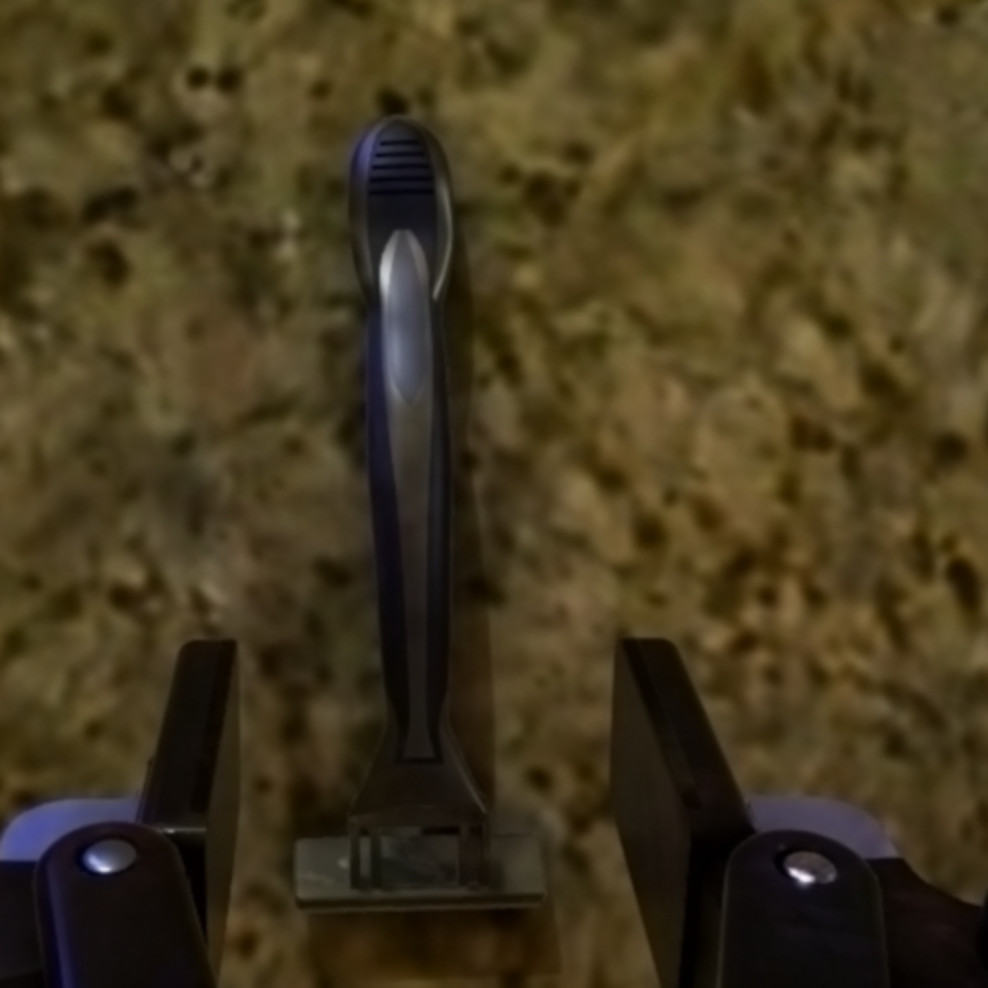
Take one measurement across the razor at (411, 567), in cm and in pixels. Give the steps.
True span ≈ 12.6 cm
Edges: (400, 116), (420, 909)
Span in the image = √((420 - 400)² + (909 - 116)²) = 793 px
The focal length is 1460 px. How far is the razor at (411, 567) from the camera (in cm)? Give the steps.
Depth = focal length · true span / span in the image = 1460 · 12.6 / 793 = 23.2 cm
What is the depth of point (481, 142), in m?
0.243
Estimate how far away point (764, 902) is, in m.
0.112
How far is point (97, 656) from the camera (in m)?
0.239
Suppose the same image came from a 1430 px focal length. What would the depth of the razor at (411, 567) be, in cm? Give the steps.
Depth = focal length · true span / span in the image = 1430 · 12.6 / 793 = 22.7 cm
